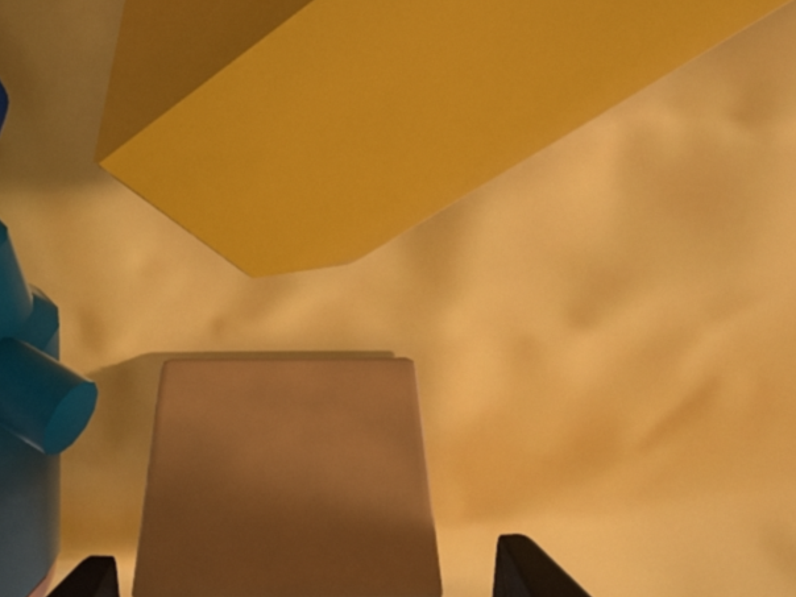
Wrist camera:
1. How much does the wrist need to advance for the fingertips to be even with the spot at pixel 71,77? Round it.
approximately 1 cm
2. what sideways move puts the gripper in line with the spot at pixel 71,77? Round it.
left by 2 cm
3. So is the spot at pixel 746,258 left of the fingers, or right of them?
right
